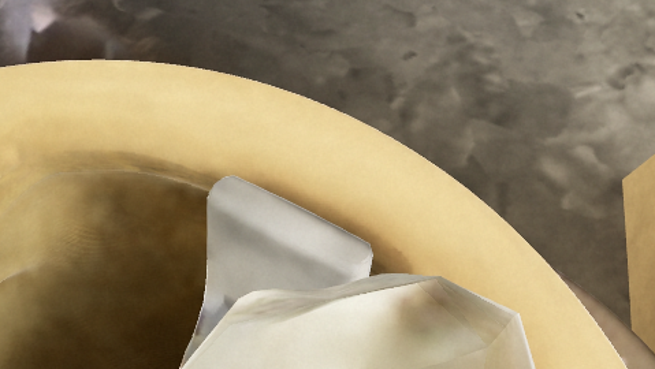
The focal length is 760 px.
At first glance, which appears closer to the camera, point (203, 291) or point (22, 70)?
point (22, 70)

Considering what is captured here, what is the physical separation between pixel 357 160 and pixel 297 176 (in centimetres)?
1.4

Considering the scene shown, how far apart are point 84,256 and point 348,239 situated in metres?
0.122

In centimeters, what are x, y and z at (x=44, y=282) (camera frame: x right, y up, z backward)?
(-9.5, -3.3, -25.1)

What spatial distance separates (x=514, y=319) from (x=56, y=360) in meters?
0.243

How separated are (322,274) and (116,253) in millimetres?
115

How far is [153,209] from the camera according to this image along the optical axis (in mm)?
231

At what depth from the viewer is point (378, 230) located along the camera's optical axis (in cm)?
16.3

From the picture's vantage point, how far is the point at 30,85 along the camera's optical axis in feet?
0.614

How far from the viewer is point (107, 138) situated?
7.22 inches

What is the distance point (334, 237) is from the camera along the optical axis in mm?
160

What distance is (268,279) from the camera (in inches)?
6.57

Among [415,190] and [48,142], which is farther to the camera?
[48,142]

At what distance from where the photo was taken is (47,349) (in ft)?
0.917

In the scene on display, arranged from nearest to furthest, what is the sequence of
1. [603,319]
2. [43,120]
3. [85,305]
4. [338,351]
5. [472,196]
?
1. [338,351]
2. [472,196]
3. [43,120]
4. [85,305]
5. [603,319]

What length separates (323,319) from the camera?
7.6 centimetres

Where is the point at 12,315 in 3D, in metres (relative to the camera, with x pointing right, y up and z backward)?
(-0.108, -0.045, -0.258)

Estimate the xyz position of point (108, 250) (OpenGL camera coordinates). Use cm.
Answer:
(-7.2, -2.2, -24.8)

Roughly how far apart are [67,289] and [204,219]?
0.209 feet

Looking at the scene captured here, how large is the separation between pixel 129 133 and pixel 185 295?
0.106 m

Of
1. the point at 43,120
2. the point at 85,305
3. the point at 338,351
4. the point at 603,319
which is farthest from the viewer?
the point at 603,319

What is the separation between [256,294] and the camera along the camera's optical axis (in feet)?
0.325

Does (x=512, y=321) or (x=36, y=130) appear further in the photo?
(x=36, y=130)
